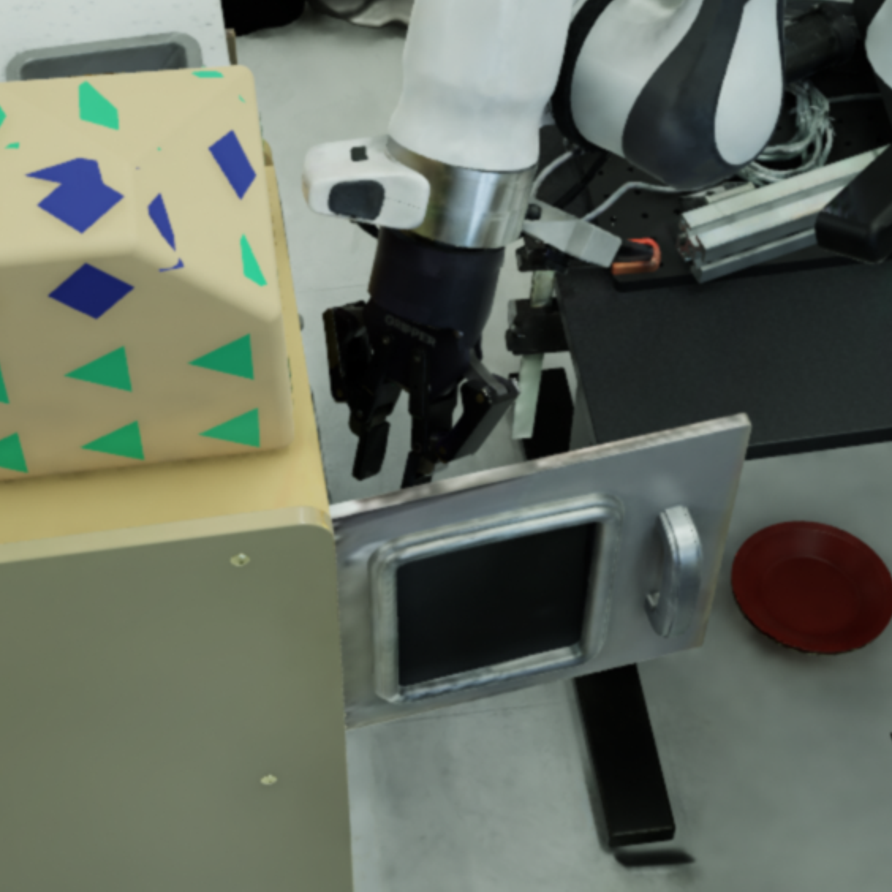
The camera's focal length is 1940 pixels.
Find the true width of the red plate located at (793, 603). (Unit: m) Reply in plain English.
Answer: Edge to edge, the red plate located at (793, 603) spans 0.18 m.
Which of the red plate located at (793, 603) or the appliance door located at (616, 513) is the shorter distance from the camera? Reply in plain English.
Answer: Of the red plate located at (793, 603) and the appliance door located at (616, 513), the shallower in depth is the appliance door.
